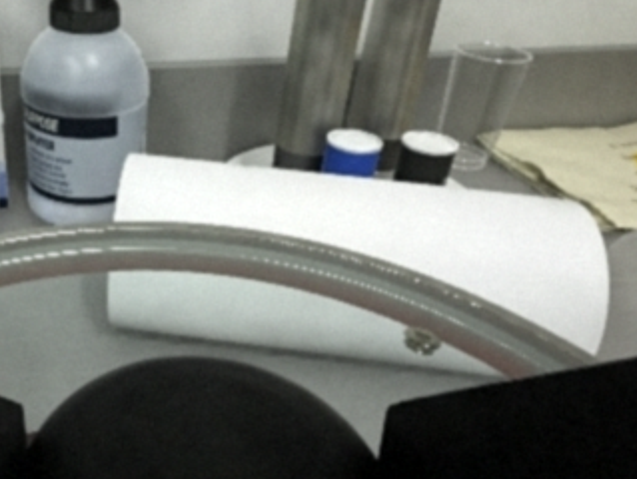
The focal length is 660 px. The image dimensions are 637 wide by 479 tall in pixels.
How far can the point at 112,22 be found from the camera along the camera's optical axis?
0.46 metres

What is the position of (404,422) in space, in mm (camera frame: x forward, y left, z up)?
(81, -8, -21)

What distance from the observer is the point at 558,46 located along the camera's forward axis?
0.80m

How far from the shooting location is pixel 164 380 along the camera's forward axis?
3.25 inches

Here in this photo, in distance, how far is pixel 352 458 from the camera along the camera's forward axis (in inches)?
3.20

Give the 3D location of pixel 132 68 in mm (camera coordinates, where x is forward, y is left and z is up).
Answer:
(472, 141, 128)

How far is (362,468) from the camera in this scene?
0.08 meters

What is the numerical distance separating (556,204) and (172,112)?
32.9cm

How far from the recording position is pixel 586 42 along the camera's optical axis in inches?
32.24

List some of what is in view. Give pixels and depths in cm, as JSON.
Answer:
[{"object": "tall silver cylinder", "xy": [318, 10], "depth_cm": 48.8}, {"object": "clear drinking glass", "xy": [468, 106], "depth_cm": 69.1}, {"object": "spray bottle", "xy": [80, 52], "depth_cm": 44.4}]

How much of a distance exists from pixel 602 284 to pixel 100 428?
0.38 meters

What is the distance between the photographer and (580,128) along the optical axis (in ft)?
2.83

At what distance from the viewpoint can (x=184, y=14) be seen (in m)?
0.58
